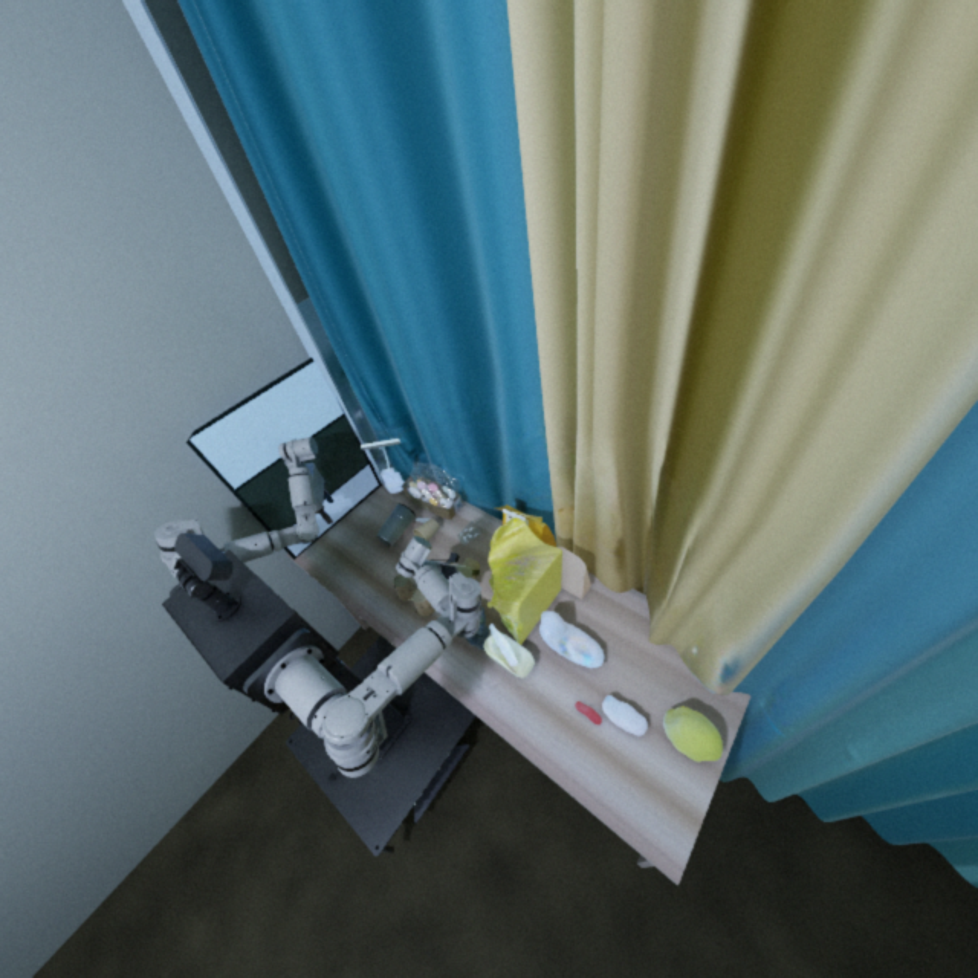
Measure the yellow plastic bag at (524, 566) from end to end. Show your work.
Real size ≈ 26.1 cm
Edges: (494, 608), (542, 541)
Apparent size = √((542 − 494)² + (608 − 541)²) = 82 px
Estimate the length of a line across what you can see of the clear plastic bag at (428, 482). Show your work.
Real size ≈ 21.4 cm
Edges: (409, 476), (458, 492)
Apparent size = √((458 − 409)² + (492 − 476)²) = 52 px
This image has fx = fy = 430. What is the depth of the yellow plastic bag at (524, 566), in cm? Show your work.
Distance = focal length × real size / apparent size = 430 × 26.1 / 82 = 136.9 cm
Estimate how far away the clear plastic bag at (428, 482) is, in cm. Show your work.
Distance = focal length × real size / apparent size = 430 × 21.4 / 52 = 177.0 cm
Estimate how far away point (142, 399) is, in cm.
118.1
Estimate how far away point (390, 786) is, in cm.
155.3
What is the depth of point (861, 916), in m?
1.352
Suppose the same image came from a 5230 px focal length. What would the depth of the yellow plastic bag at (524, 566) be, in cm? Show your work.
Distance = focal length × real size / apparent size = 5230 × 26.1 / 82 = 1664.7 cm
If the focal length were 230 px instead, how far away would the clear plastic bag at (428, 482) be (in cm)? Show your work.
Distance = focal length × real size / apparent size = 230 × 21.4 / 52 = 94.7 cm
